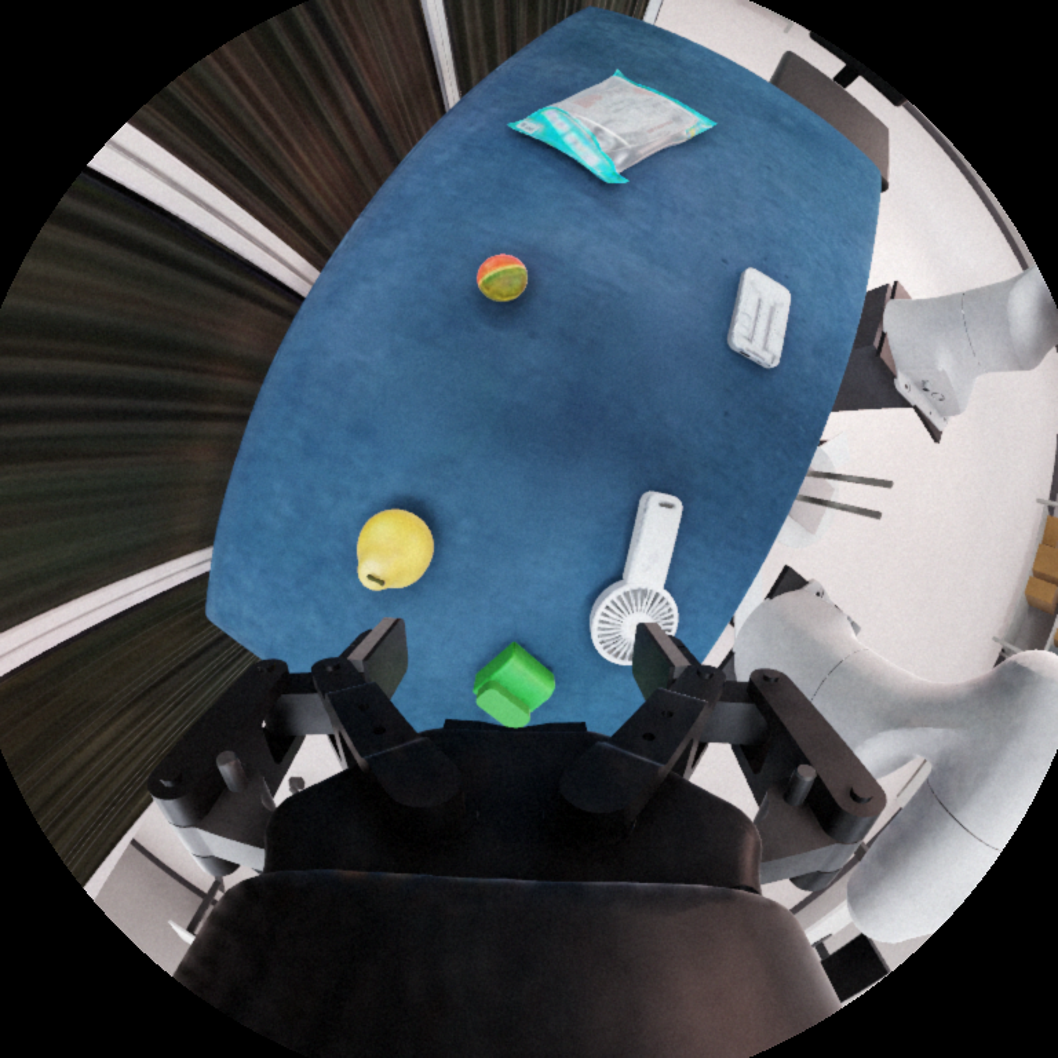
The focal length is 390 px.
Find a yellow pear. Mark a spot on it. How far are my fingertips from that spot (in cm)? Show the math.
Where the fingertips would meet: at (519, 640), depth ≈ 14.5 cm
Yellow pear: at (389, 536), depth ≈ 32.2 cm
Forward = object depth - fingertip depth = 32.2 - 14.5 = 17.7 cm
Right of the fingertips ≈ -11.6 cm
Down from the fingertips ≈ -3.6 cm
Straight-line distance = sqrt(forward^2 + right^2 + down^2) = sqrt(17.7^2 + (-11.6)^2 + (-3.6)^2) = 21.5 cm
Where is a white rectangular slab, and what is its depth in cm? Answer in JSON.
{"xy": [768, 301], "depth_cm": 33.1}
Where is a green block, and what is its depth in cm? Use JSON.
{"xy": [507, 703], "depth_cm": 37.1}
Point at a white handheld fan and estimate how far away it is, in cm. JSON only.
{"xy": [631, 605], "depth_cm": 39.3}
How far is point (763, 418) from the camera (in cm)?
37.4
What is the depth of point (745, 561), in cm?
40.4
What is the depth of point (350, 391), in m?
0.360
